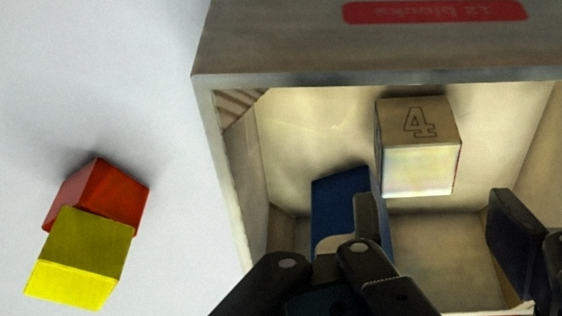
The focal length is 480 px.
| lateral gap from the gripper to the yellow block near (x=80, y=266) | 13.2 cm to the left |
| required fingertip move to reach the toy block near (x=405, y=124) | 0.7 cm to the left, then 2.6 cm up, then 2.3 cm forward |
| the red block near (x=118, y=196) L-R distance from jaws | 13.1 cm to the left |
